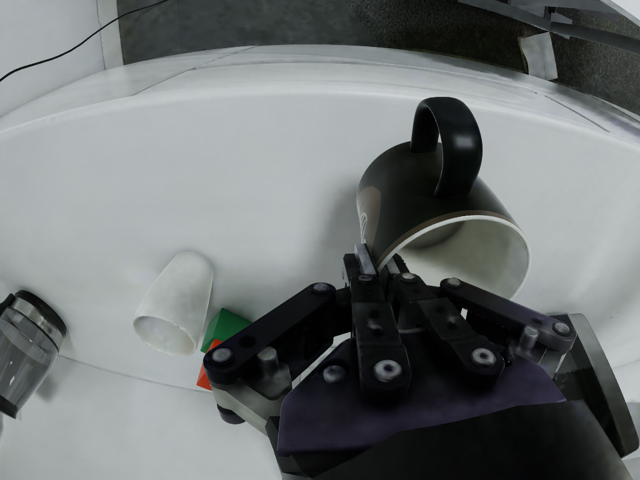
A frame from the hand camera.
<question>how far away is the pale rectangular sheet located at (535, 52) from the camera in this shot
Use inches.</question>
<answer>33.4 in</answer>
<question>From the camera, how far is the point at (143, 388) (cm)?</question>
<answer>58.0 cm</answer>
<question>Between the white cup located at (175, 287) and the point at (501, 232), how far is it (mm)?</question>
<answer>280 mm</answer>
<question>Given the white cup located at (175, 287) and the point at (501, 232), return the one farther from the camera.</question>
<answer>the white cup located at (175, 287)</answer>
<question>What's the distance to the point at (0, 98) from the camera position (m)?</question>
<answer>0.448 m</answer>
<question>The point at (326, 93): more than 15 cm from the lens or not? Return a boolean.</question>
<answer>true</answer>
